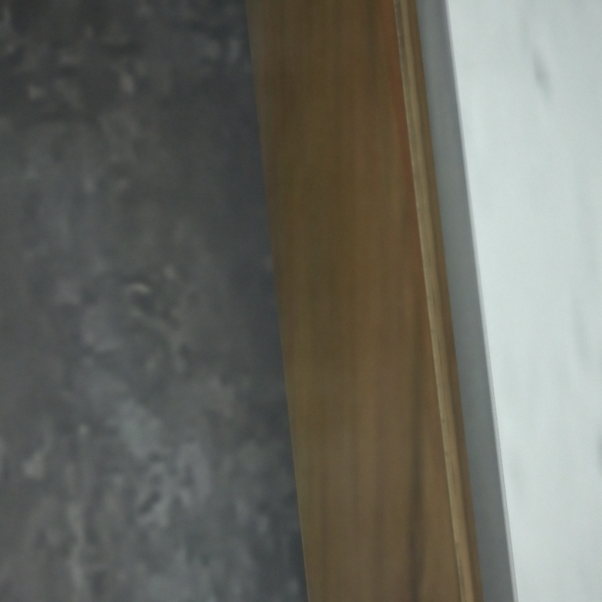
Can you tell how far the spot at (x=3, y=200) is from the camera? Answer in millimeters. Answer in a sentence.
The z-distance from the camera to the spot at (x=3, y=200) is 1176mm.
Range to the spot at (x=581, y=477)? Answer in millimeters. Answer in a sentence.
The camera depth at the spot at (x=581, y=477) is 306mm.
Let me know the depth of the spot at (x=453, y=388). Answer in millimeters. Answer in a sentence.
The image puts the spot at (x=453, y=388) at a depth of 496mm.
